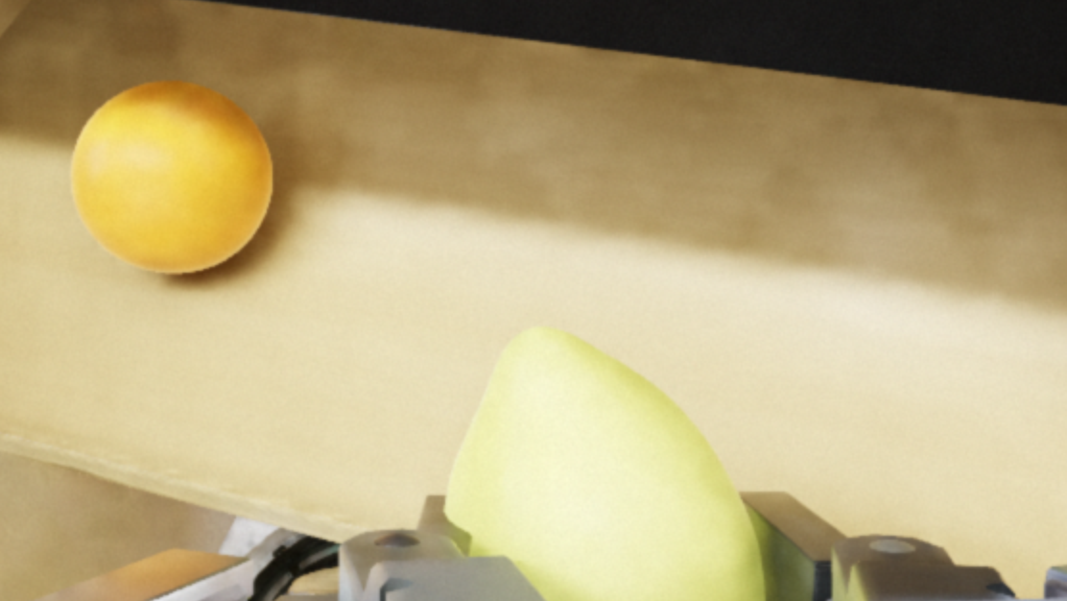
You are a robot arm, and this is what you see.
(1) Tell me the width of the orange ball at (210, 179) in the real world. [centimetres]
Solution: 4.0
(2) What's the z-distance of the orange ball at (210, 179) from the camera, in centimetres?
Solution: 26.2
